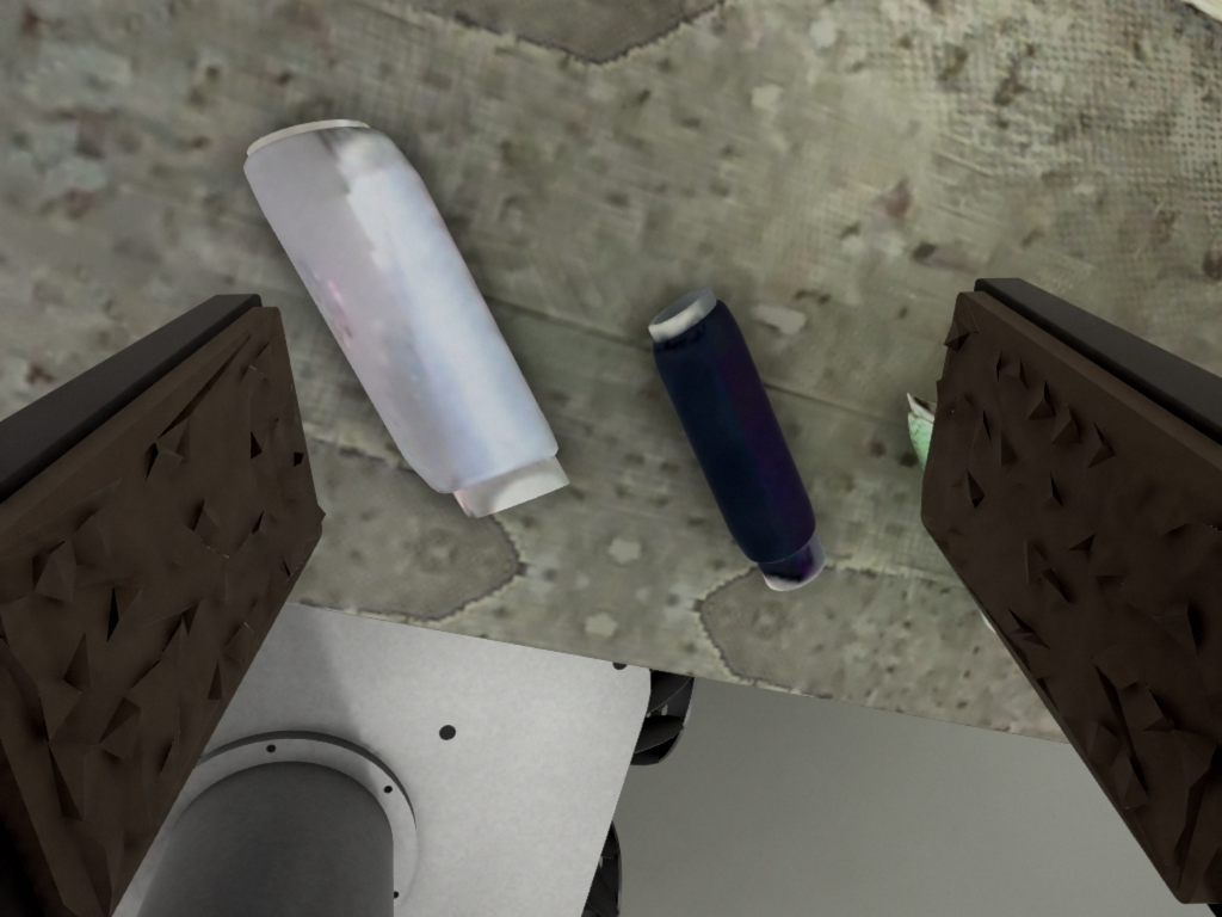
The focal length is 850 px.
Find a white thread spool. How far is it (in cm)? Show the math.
Pixel: (383, 246)
Edges: (301, 124), (518, 503)
Size in the image = √((518 - 301)² + (503 - 124)²) = 437 px
Real size ≈ 6.2 cm
Depth = focal length × real size / size in the image = 850 × 6.2 / 437 = 12.1 cm
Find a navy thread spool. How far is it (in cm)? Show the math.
Pixel: (717, 407)
Edges: (678, 299), (797, 587)
Size in the image = √((797 - 678)² + (587 - 299)²) = 312 px
Real size ≈ 5.3 cm
Depth = focal length × real size / size in the image = 850 × 5.3 / 312 = 14.4 cm
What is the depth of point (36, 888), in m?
0.046
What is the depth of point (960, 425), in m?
0.077
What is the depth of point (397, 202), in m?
0.120
